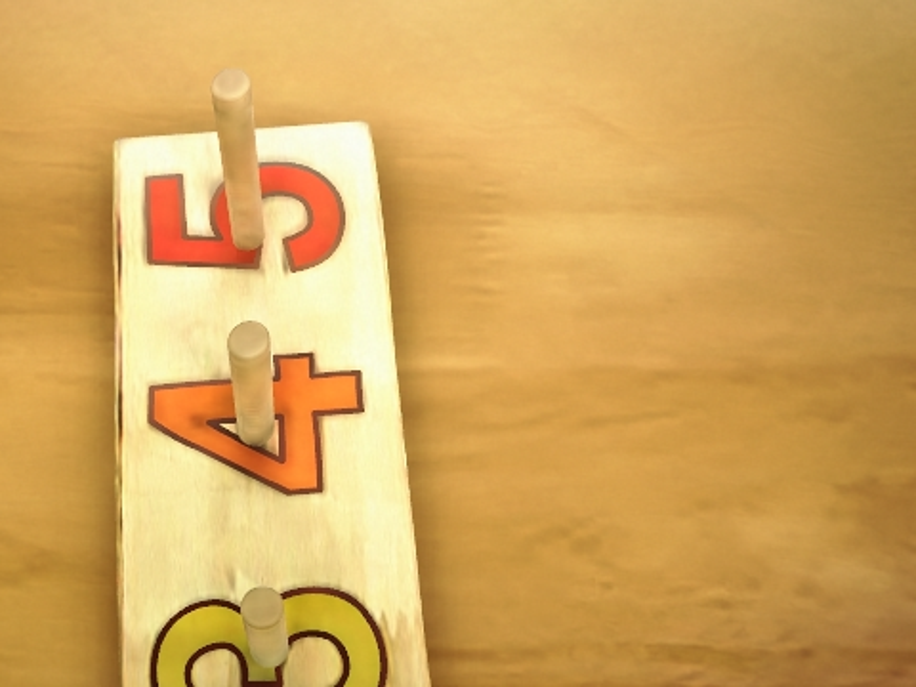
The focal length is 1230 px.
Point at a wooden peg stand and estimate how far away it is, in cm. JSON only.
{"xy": [250, 374], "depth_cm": 20.1}
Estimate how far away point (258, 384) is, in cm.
20.6
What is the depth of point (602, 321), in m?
0.253
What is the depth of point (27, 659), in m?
0.229
